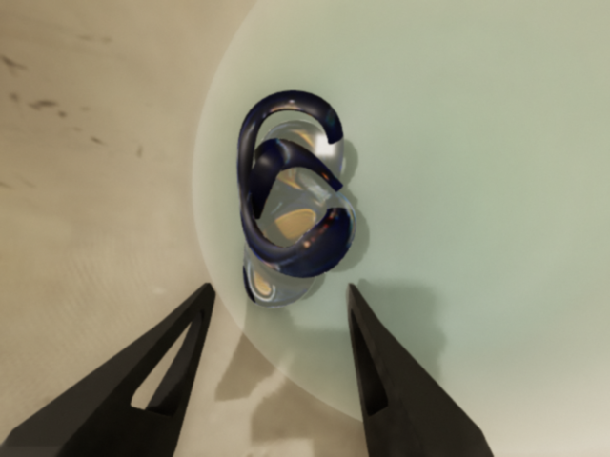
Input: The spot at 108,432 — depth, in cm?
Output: 6.1 centimeters
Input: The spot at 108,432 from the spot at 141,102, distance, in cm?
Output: 15.9 centimeters
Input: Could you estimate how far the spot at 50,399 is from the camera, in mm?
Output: 98 millimeters
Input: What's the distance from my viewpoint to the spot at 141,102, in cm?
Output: 11.7 centimeters
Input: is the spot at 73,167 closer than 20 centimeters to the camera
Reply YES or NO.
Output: YES
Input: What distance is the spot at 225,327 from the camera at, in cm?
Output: 14.9 centimeters
